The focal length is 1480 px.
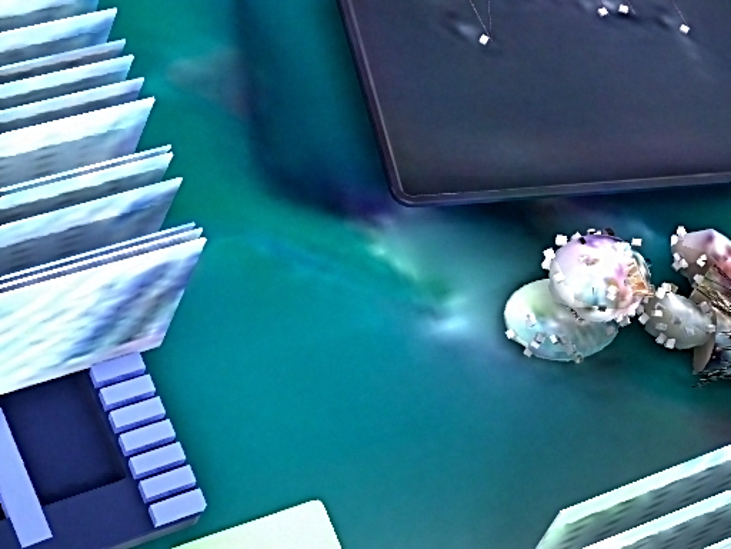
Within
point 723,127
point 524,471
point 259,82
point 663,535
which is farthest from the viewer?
point 723,127

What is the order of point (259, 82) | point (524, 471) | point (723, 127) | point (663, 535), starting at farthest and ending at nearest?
1. point (723, 127)
2. point (259, 82)
3. point (524, 471)
4. point (663, 535)

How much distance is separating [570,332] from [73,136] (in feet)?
1.008

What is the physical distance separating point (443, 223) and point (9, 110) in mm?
294

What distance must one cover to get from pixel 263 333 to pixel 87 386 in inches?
4.09

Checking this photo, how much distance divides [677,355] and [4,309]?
40.9cm

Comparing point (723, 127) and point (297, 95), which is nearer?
point (297, 95)

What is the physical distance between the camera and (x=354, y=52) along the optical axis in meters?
0.872

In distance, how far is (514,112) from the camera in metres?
0.907

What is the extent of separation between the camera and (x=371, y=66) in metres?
0.895

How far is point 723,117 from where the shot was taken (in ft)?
3.107

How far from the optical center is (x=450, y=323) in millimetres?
832

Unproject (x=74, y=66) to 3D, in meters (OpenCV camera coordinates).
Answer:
(-0.136, -0.098, 0.694)

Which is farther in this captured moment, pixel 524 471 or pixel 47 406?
pixel 524 471

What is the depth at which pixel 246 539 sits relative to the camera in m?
0.742

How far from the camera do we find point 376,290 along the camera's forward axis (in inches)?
32.66

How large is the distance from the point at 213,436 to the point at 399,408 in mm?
104

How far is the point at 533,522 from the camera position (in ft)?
2.588

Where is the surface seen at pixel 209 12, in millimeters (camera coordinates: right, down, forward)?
(-94, -158, 889)

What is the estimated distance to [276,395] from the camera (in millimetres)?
785

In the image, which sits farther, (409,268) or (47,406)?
(409,268)

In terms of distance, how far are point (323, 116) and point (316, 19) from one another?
71mm

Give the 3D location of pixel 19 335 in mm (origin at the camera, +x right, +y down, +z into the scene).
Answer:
(-155, 27, 663)
